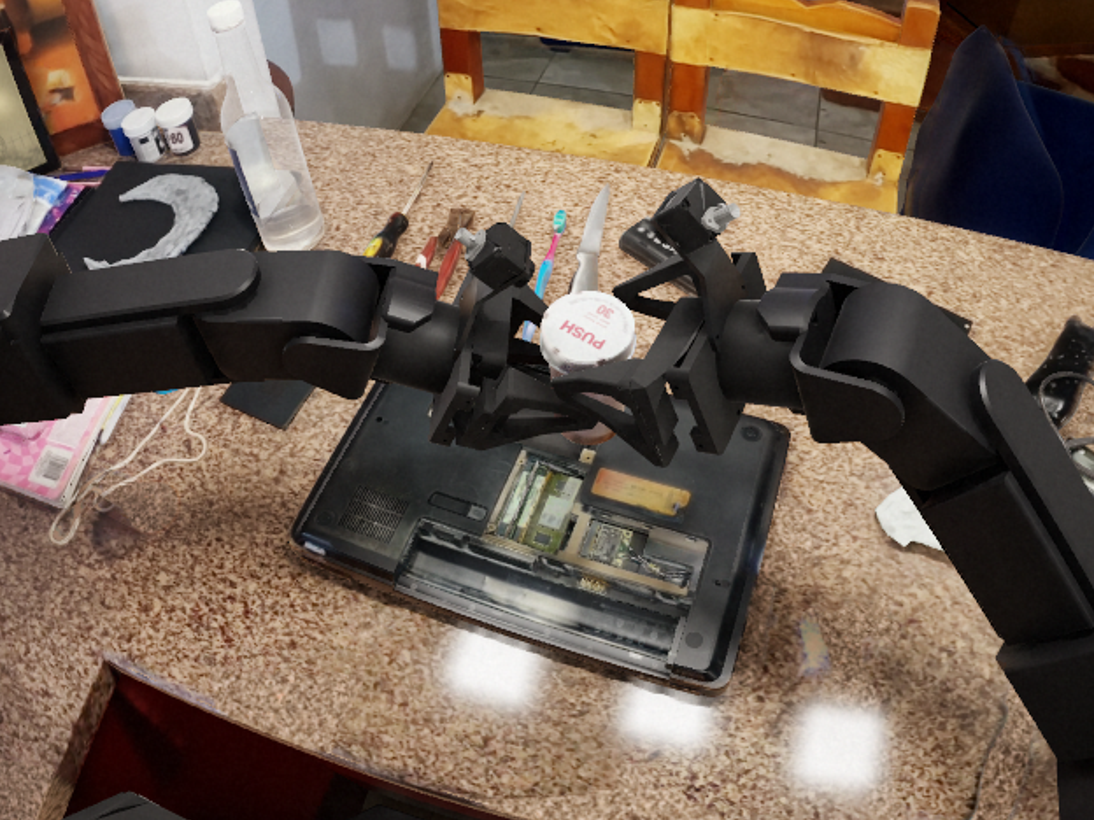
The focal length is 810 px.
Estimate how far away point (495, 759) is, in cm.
49.9
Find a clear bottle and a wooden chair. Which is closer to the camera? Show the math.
Clear bottle: pixel (253, 109), depth ≈ 64.8 cm
Wooden chair: pixel (812, 56), depth ≈ 111.4 cm
Depths: 64.8 < 111.4
Closer to the camera: clear bottle
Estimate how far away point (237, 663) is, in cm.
52.1
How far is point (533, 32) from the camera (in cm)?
118.5
